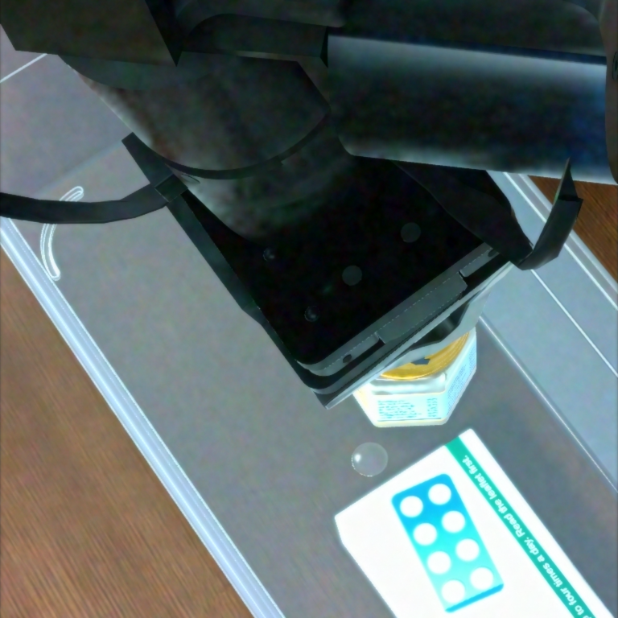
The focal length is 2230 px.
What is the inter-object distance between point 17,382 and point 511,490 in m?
0.170

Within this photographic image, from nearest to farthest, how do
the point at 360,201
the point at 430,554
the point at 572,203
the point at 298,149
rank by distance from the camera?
the point at 572,203, the point at 298,149, the point at 360,201, the point at 430,554

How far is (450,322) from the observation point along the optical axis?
630 millimetres

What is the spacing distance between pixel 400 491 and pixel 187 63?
0.243m

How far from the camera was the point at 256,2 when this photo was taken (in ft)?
1.431

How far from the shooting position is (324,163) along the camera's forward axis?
1.695 feet

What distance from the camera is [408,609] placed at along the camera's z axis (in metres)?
0.657

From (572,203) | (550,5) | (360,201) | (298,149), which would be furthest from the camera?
(360,201)

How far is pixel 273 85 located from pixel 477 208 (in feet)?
0.174

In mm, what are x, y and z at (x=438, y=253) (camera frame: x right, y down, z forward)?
(32, -14, 547)

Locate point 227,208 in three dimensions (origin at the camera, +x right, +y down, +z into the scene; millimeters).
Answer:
(-20, -24, 533)

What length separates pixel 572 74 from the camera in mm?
438

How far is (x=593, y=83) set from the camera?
437 millimetres

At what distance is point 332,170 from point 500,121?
81mm

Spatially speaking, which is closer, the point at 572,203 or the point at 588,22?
the point at 588,22

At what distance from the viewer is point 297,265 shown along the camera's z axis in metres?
0.556

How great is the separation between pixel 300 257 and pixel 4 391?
7.99 inches

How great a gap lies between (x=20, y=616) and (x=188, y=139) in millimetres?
254

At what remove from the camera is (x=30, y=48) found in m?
0.448

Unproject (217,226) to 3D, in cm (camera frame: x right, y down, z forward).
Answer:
(-2.3, -2.1, 56.5)

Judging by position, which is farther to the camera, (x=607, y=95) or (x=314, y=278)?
(x=314, y=278)

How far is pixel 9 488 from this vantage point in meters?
0.715

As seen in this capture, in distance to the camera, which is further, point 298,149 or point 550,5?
point 298,149
